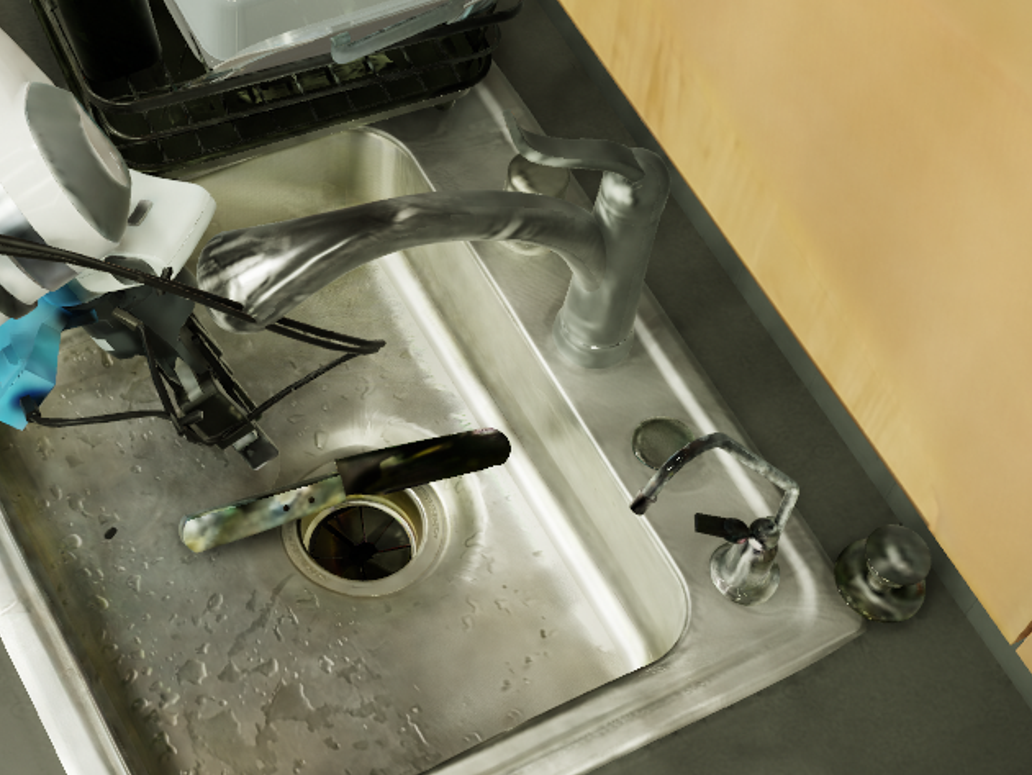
Give your best guess for how wide the sink stopper is. (Unit: metres) Number only.

0.06

Which sits in front relative to the camera, the tap spout or the knife?

tap spout

Can you estimate how far the dish rack at x=482, y=22 is from the sink stopper at x=865, y=574? (Unit: metres) Number only.

0.45

